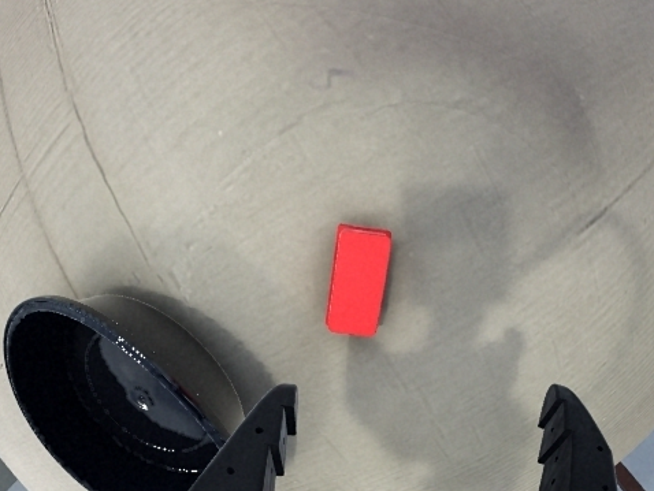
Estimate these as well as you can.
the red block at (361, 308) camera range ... 10.7 centimetres
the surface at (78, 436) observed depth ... 12.5 centimetres
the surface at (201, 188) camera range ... 11.6 centimetres
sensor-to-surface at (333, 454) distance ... 13.9 centimetres
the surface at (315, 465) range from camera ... 14.1 centimetres
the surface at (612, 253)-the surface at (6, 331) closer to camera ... The surface at (6, 331)
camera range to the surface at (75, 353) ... 13.3 centimetres
